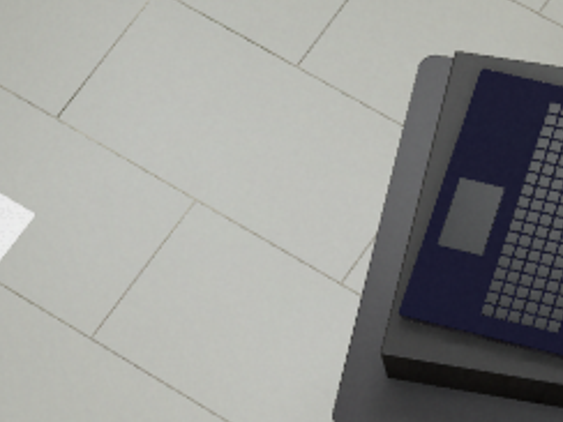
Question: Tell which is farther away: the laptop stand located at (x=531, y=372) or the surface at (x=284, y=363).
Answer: The surface at (x=284, y=363)

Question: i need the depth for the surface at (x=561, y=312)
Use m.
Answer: 4.48 metres

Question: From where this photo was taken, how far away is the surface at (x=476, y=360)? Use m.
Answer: 4.49 metres

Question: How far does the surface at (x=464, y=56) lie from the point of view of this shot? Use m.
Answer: 4.69 metres

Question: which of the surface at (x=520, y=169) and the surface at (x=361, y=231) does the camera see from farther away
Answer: The surface at (x=361, y=231)

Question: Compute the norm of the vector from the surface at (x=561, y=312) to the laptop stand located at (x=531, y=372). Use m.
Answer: 0.09 metres

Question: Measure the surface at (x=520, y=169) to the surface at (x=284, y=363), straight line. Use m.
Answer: 0.98 metres

